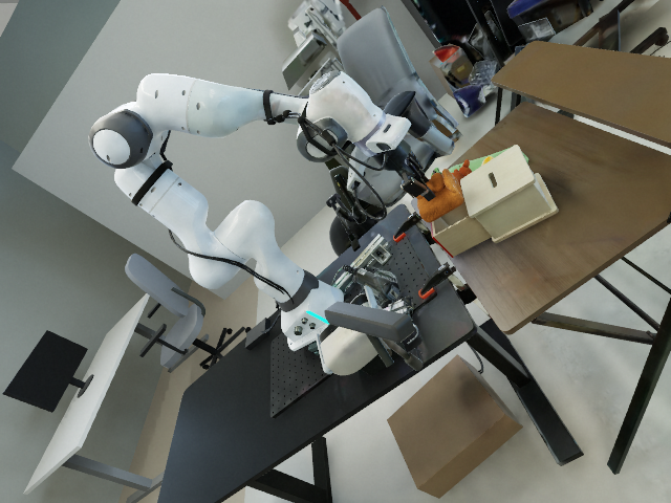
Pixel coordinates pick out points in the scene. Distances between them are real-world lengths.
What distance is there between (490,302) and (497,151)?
1.651 ft

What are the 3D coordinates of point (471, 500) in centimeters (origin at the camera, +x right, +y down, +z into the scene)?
(45.8, 84.0, 134.4)

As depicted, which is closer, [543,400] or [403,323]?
[403,323]

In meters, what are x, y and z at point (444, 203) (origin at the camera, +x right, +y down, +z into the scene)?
(0.244, -0.107, 0.897)

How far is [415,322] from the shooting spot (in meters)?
0.965

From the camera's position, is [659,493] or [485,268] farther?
[659,493]

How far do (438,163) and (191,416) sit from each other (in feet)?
6.939

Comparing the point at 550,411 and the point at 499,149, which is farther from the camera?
the point at 550,411

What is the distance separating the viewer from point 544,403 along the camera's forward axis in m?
1.318

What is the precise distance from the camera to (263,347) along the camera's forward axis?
56.16 inches

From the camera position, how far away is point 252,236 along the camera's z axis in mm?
947

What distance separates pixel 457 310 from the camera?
0.893m

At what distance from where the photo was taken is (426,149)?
5.975ft

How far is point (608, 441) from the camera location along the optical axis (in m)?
1.163

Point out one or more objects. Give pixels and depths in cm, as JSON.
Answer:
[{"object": "wooden toy coin box", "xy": [502, 212], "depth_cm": 88.0}]

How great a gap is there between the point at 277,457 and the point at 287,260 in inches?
20.26

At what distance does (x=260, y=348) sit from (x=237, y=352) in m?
0.163

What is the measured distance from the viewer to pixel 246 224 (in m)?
0.938
